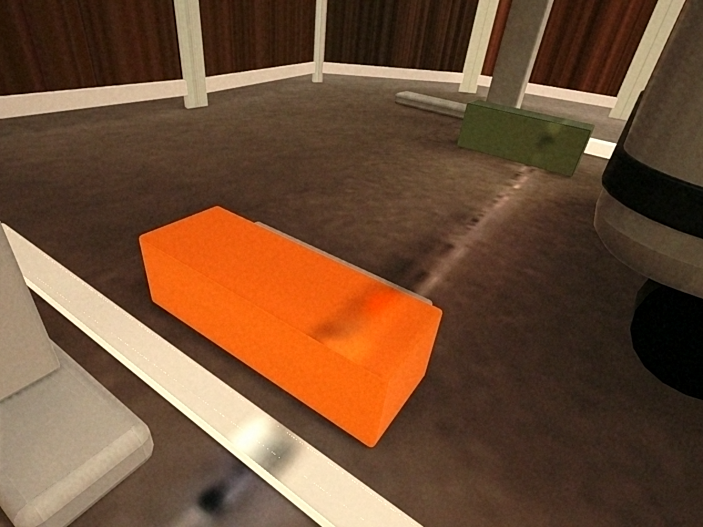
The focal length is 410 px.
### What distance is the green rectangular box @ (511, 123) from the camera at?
~814 mm

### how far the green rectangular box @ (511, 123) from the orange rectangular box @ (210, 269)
~718 mm

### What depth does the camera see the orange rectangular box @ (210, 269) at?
~308 mm

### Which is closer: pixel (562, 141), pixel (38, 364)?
pixel (38, 364)

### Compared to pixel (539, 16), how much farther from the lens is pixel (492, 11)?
~419 mm

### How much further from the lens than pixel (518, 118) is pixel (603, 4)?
~427 mm

